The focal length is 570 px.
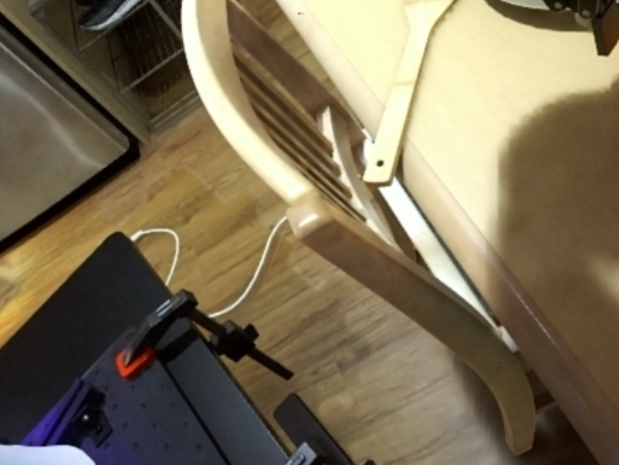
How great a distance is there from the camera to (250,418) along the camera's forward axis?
51.8 centimetres

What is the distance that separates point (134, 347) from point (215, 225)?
113.4 centimetres

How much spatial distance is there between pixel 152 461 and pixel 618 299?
40.0cm

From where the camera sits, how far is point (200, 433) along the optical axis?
1.700 ft

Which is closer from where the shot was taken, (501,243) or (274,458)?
(501,243)

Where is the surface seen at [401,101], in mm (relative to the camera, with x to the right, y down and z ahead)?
(86, -127, 557)

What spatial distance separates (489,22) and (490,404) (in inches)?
31.97

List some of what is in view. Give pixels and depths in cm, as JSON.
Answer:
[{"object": "wooden chair", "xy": [321, 168], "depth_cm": 74.0}]

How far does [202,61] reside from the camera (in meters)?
0.563

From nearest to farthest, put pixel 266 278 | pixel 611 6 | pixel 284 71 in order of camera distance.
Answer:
pixel 611 6
pixel 284 71
pixel 266 278

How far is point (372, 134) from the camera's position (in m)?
0.578

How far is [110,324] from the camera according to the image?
0.641m

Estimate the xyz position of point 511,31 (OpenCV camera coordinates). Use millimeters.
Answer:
(188, -189, 550)

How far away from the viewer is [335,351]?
1.340 meters

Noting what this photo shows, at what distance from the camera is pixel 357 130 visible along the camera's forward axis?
98.1 cm

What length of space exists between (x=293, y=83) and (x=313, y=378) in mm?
731

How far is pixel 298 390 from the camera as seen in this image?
133.4 centimetres

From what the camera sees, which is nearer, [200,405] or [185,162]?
[200,405]
